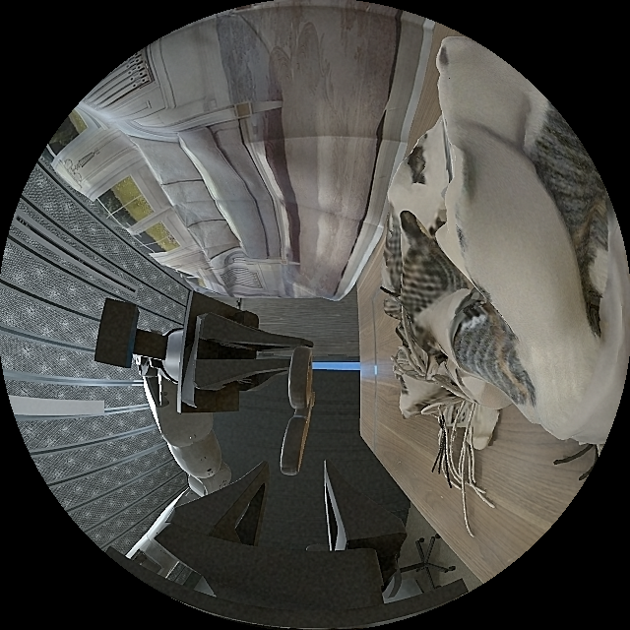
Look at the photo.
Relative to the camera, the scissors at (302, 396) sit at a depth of 11 cm.
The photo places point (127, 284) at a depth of 118 cm.
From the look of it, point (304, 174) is 36 cm from the camera.
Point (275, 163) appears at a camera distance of 33 cm.
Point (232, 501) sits 6 cm from the camera.
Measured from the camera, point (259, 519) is 8 cm away.
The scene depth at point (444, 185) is 12 cm.
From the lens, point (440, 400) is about 18 cm away.
